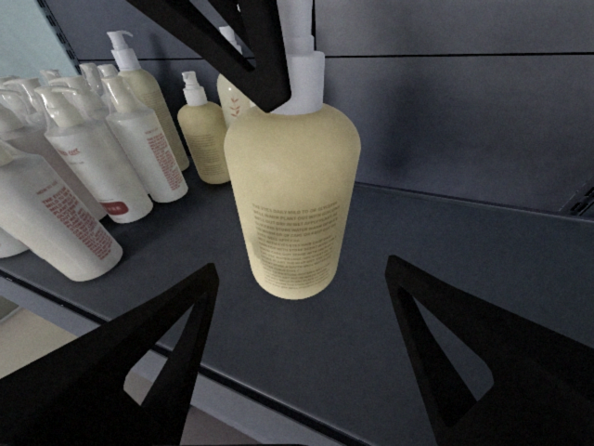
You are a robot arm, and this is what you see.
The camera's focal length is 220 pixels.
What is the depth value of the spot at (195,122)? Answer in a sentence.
From where the picture was taken, the spot at (195,122) is about 32.3 cm away.
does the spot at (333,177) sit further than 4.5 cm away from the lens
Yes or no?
Yes.
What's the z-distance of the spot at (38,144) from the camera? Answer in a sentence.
From where the picture was taken, the spot at (38,144) is about 26.2 cm away.
